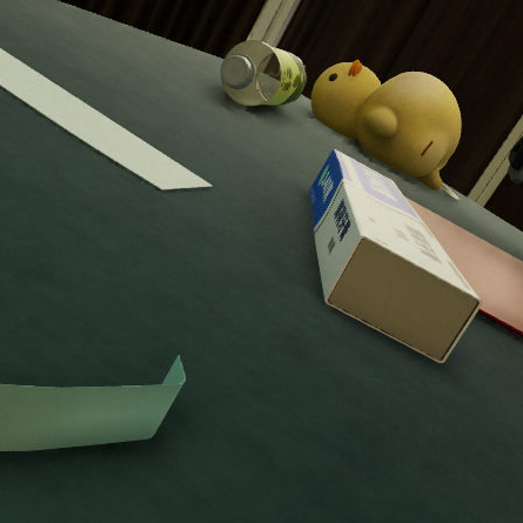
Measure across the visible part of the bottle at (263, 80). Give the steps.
Actual size ≈ 5.8 cm
Endpoints: (263, 42), (263, 104)
Size in the image = 104 - 42 = 62 px
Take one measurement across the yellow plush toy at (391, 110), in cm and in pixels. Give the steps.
Actual size ≈ 19.5 cm
Endpoints: (322, 72), (456, 146)
Size in the image = sqrt((456 - 322)^2 + (146 - 72)^2) = 153 px
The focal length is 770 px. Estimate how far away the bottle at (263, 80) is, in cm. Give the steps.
Depth = focal length * actual size / size in the image = 770 * 5.8 / 62 = 72.0 cm
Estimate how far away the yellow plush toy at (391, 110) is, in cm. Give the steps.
Depth = focal length * actual size / size in the image = 770 * 19.5 / 153 = 98.1 cm
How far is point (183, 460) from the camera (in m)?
0.193
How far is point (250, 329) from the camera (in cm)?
28.7
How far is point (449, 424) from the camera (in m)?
0.304
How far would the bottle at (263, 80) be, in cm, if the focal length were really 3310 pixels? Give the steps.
Depth = focal length * actual size / size in the image = 3310 * 5.8 / 62 = 309.6 cm
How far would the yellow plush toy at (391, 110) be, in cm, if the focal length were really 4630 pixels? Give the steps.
Depth = focal length * actual size / size in the image = 4630 * 19.5 / 153 = 590.1 cm
